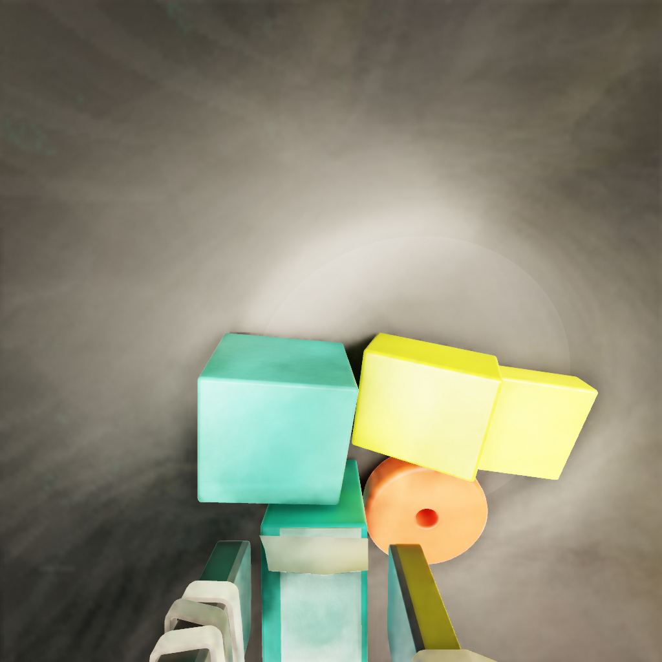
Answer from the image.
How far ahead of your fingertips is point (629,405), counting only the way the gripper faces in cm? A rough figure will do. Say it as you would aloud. two centimetres
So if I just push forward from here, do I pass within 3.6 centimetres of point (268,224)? no
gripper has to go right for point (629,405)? yes
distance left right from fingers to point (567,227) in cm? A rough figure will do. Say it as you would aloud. six centimetres to the right
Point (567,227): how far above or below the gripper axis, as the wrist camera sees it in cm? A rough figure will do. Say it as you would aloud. eight centimetres up
